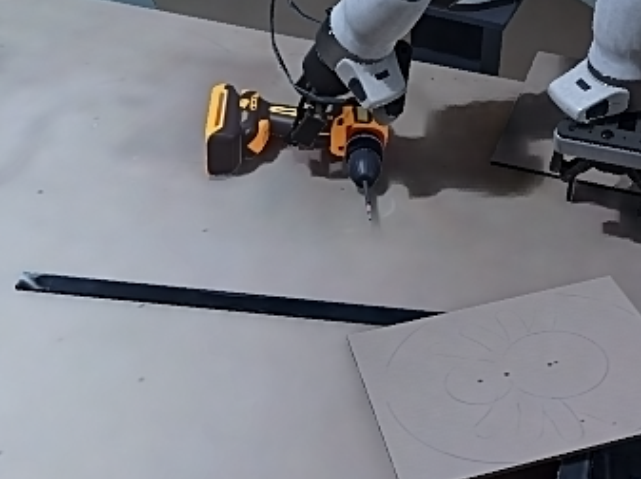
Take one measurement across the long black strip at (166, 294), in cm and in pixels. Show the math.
True span ≈ 46.9 cm
Opposite edges: (19, 280), (416, 319)
Apparent span = √((416 − 19)² + (319 − 280)²) = 399 px
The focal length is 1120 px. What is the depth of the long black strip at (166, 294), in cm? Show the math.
Distance from the camera = focal length × true span ÷ apparent span = 1120 × 46.9 ÷ 399 = 131.6 cm
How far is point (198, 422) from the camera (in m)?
1.160
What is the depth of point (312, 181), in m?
1.491
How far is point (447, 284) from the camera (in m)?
1.336
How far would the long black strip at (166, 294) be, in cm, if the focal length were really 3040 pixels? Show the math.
Distance from the camera = focal length × true span ÷ apparent span = 3040 × 46.9 ÷ 399 = 357.3 cm
